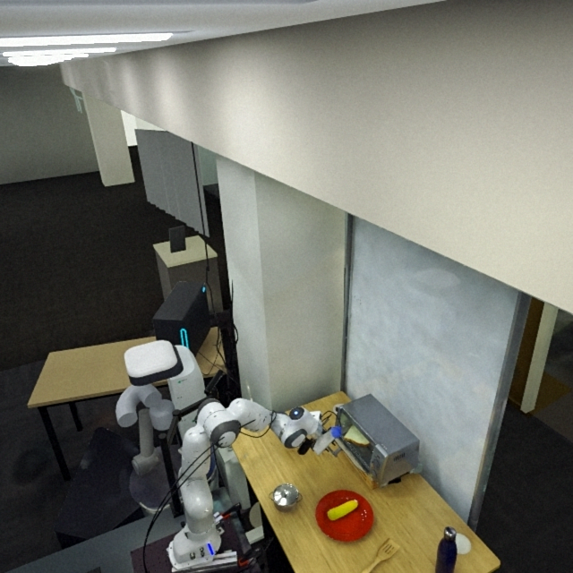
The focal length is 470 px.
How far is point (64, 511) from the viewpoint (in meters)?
2.826

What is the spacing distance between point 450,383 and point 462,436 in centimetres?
23.7

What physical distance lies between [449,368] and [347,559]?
0.896 meters

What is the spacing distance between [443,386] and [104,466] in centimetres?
232.1

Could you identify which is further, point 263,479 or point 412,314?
point 263,479

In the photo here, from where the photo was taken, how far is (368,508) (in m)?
2.092

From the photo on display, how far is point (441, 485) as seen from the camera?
7.315 feet

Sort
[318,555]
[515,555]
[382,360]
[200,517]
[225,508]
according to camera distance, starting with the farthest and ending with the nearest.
[515,555] > [382,360] > [225,508] > [318,555] > [200,517]

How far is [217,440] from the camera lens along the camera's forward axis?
1.711 m

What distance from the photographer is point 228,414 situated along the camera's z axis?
178.7 cm

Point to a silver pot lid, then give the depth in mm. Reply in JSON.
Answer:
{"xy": [291, 495], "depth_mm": 2132}

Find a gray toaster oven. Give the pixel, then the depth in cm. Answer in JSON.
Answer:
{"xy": [385, 437], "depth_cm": 216.6}

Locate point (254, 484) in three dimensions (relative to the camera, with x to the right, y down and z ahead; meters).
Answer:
(-0.155, 0.967, 2.269)

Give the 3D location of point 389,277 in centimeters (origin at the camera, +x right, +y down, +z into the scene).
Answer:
(49.8, -4.1, 224.0)

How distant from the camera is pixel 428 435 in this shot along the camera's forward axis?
2238mm

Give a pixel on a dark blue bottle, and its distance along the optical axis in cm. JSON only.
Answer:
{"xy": [444, 561], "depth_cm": 175.8}

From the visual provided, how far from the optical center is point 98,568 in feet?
6.501

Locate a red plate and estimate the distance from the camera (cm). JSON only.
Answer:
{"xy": [359, 518], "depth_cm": 207.2}

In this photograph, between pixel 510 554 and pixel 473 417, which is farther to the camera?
pixel 510 554

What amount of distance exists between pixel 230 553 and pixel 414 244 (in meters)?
1.551

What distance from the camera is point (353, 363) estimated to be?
2737 mm

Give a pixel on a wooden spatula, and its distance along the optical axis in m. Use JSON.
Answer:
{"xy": [381, 558], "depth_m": 1.900}
